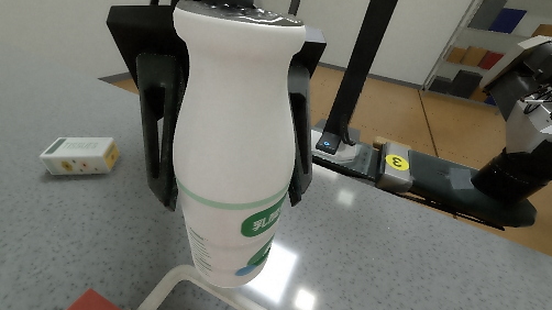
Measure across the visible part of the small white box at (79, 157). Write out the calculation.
True size ≈ 5.8 cm
Edges: (79, 137), (79, 173)
Size in pixels = 173 - 137 = 36 px
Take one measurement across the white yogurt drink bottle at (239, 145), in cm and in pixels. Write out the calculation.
True size ≈ 4.3 cm
Edges: (173, 140), (294, 150)
Size in pixels = sqrt((294 - 173)^2 + (150 - 140)^2) = 121 px
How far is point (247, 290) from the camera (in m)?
0.219
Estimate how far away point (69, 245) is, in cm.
23.4
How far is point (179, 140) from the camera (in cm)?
6.9
